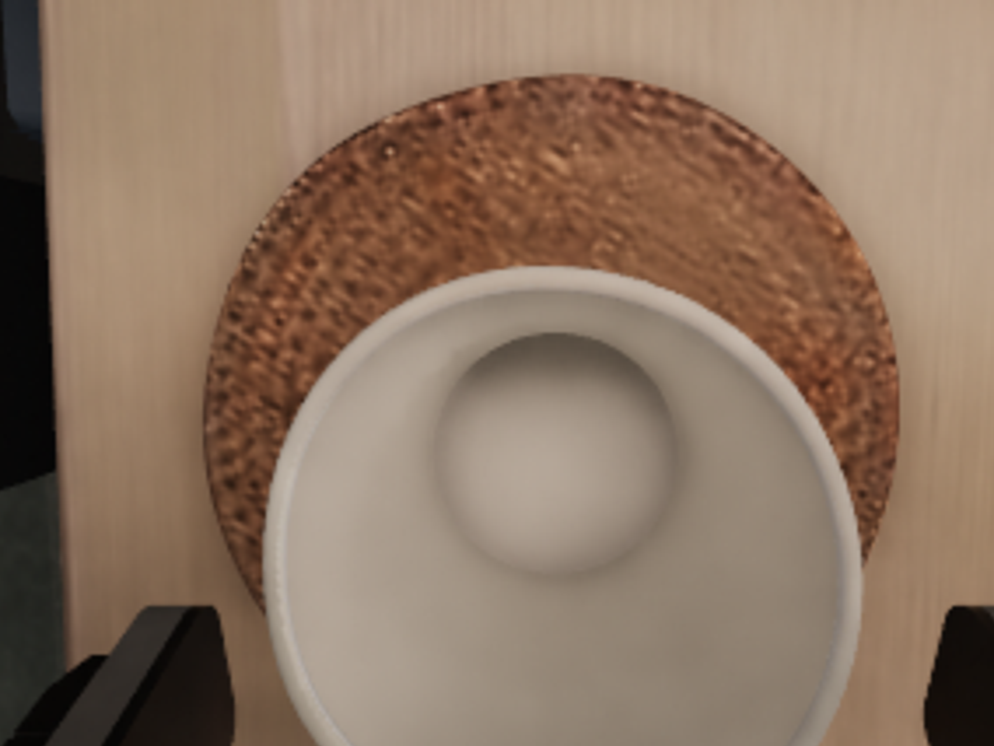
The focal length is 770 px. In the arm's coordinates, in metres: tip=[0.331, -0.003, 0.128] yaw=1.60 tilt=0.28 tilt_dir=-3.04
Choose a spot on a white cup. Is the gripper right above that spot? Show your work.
White cup: at (607, 597)
Going straight down, the gripper lands at: (564, 494)
Error right in the picture ≈ 0.008 m
Error up in the picture ≈ -0.017 m
Picture right, in the arm's axes = (cos(yaw), sin(yaw)) = (cos(1.60), sin(1.60)) = (-0.029, 1.000)
Picture up, in the arm's axes = (-sin(yaw), cos(yaw)) = (-1.000, -0.029)
Move = error right × picture right + error up × picture up = 0.008 × (-0.029, 1.000) + (-0.017) × (-1.000, -0.029) = (0.017, 0.008) m
Target = tip + move = (0.331, -0.003) + (0.017, 0.008) = (0.348, 0.005) m
Distance to move = √(0.017² + 0.008²) = 0.019 m
Lined up (within 0.02 m)? 0.019 < 0.02, so yes
